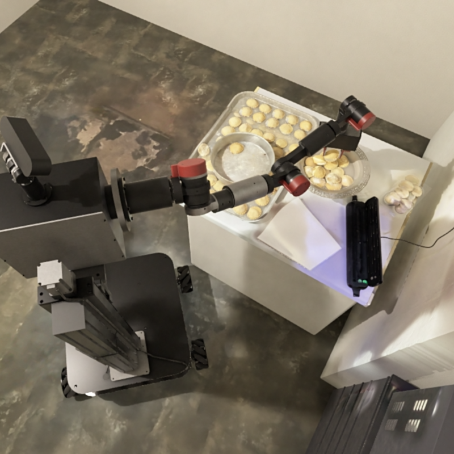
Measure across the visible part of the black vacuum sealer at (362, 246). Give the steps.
True span ≈ 11.8 cm
Opposite edges: (346, 246), (381, 246)
Span in pixels = 381 − 346 = 35 px
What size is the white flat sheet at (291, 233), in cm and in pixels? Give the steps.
True span ≈ 24.1 cm
Opposite edges: (275, 215), (318, 264)
Span in pixels = √((318 − 275)² + (264 − 215)²) = 65 px
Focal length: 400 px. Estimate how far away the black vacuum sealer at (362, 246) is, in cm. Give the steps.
Depth = focal length × true span / span in pixels = 400 × 11.8 / 35 = 134.9 cm
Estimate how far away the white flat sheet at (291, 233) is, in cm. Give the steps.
Depth = focal length × true span / span in pixels = 400 × 24.1 / 65 = 148.3 cm
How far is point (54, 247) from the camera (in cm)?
101.3
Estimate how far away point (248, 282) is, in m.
1.972
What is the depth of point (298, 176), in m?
1.147
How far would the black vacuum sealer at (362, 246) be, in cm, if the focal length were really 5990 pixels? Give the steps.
Depth = focal length × true span / span in pixels = 5990 × 11.8 / 35 = 2019.5 cm
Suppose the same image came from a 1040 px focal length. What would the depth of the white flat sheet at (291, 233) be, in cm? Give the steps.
Depth = focal length × true span / span in pixels = 1040 × 24.1 / 65 = 385.6 cm
